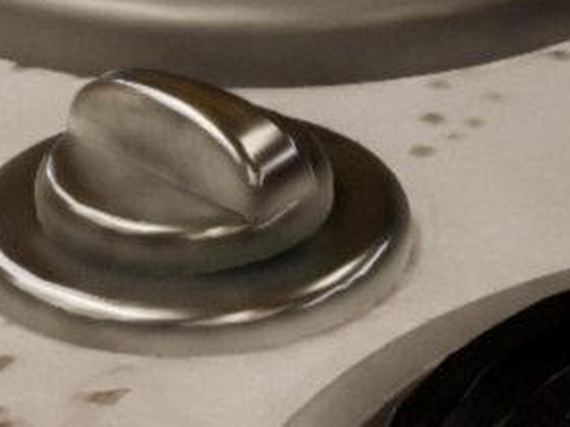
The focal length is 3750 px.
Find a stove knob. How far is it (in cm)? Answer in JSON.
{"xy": [248, 197], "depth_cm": 43.3}
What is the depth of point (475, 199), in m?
0.46
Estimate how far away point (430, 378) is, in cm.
39.0
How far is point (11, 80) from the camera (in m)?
0.49
